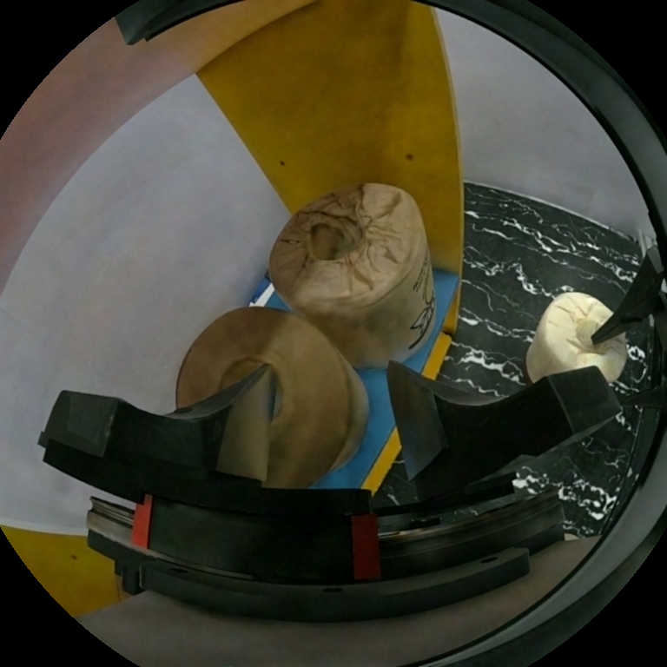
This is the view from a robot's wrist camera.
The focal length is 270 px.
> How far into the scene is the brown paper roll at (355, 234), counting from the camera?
17.3 cm
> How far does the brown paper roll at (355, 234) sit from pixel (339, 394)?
10.8 cm
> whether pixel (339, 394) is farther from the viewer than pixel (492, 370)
No
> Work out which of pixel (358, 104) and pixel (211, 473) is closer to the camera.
Pixel (211, 473)
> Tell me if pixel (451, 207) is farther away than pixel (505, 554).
Yes
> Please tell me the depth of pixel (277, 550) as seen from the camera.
2.2 cm
